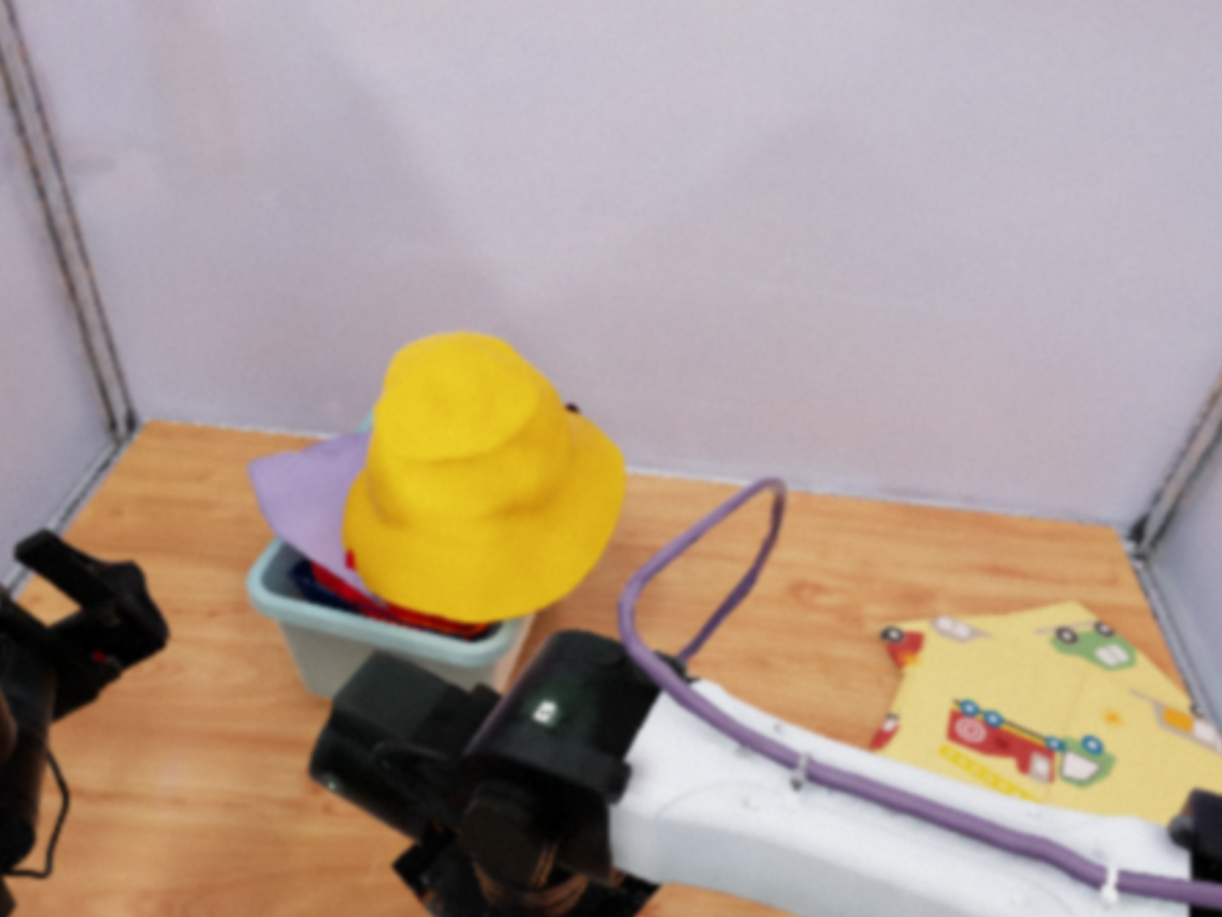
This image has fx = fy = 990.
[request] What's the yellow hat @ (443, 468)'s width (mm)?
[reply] 208 millimetres
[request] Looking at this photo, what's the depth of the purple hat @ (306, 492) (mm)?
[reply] 779 millimetres
